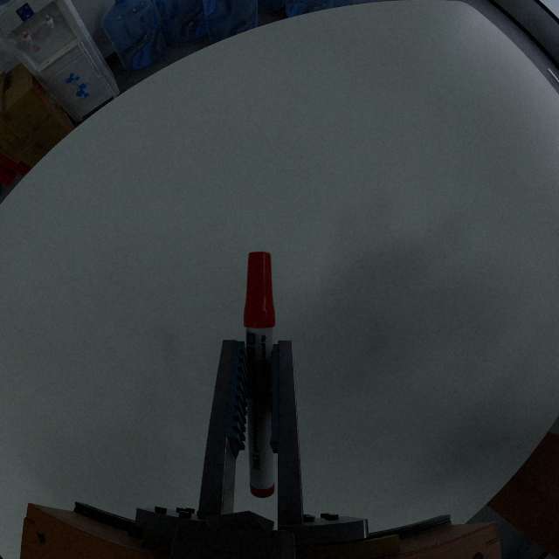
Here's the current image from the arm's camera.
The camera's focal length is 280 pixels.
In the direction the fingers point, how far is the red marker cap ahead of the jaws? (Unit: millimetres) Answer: About 11mm, forward only.
